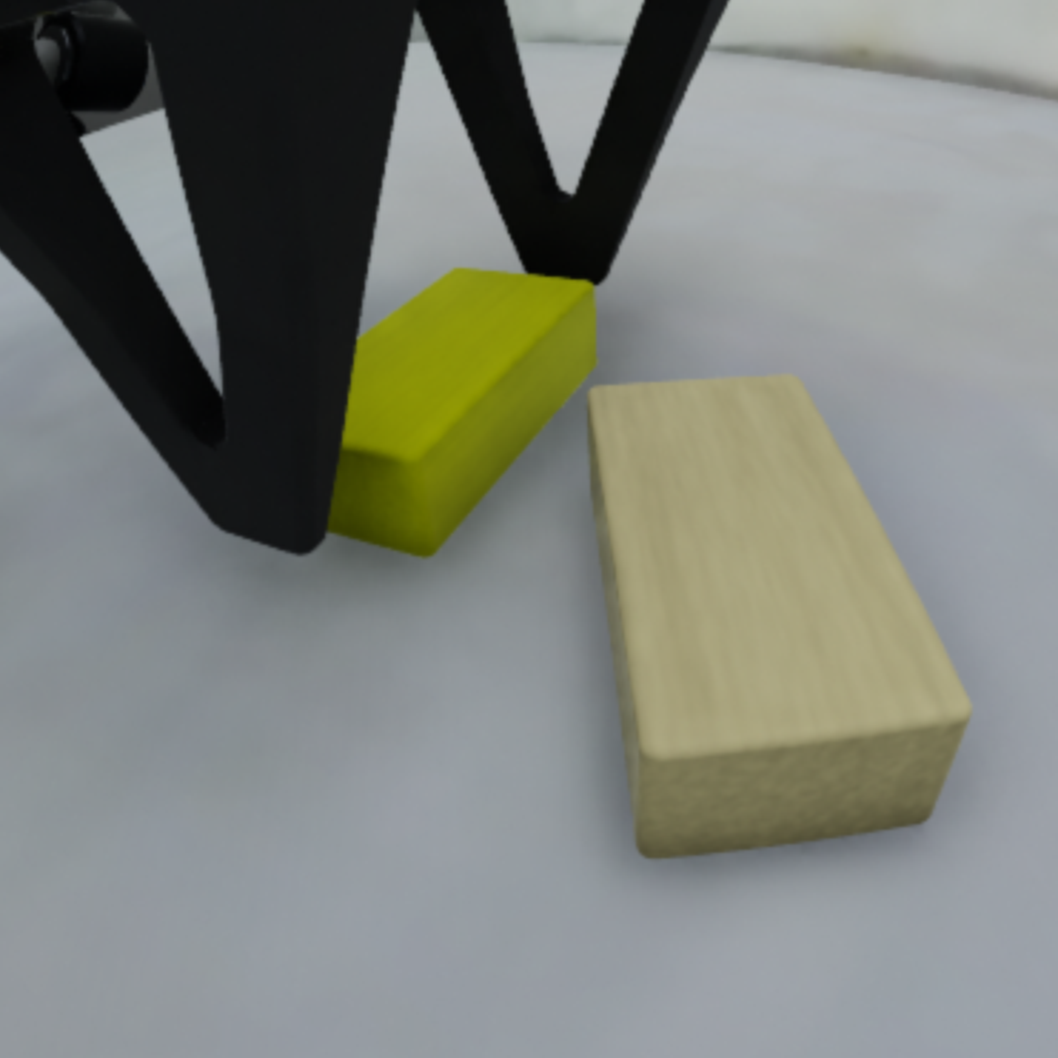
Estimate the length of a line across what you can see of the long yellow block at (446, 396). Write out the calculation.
Actual size ≈ 2.9 cm
Edges: (370, 331), (518, 457)
Size in pixels = √((518 − 370)² + (457 − 331)²) = 194 px
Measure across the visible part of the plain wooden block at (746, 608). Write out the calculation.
Actual size ≈ 2.8 cm
Edges: (607, 626), (914, 587)
Size in pixels = √((914 − 607)² + (626 − 587)²) = 309 px
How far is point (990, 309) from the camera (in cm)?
16.1
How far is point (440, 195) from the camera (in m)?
0.243
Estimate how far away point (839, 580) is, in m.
0.078
